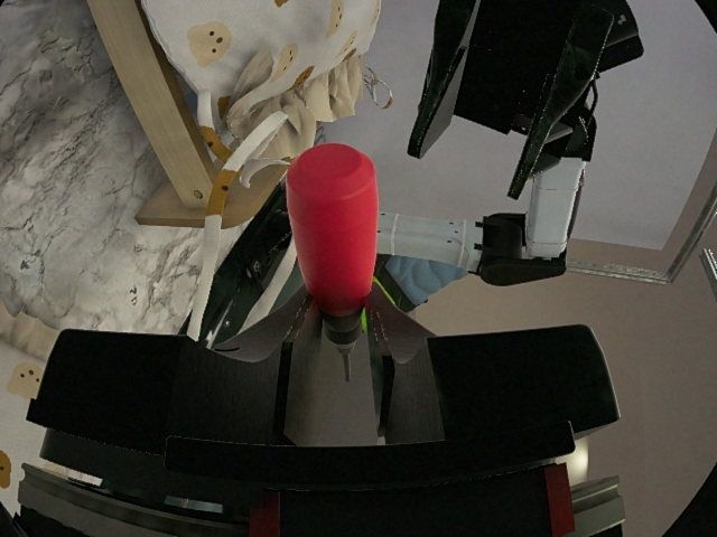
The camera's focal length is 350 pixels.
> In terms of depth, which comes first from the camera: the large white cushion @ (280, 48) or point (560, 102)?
Point (560, 102) is nearer.
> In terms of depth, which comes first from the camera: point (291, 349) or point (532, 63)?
Point (291, 349) is nearer.
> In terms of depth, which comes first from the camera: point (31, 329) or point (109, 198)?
Point (31, 329) is nearer.
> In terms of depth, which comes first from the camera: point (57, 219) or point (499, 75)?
Point (499, 75) is nearer.
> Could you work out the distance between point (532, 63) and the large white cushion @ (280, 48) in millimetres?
About 180 mm, straight-line.
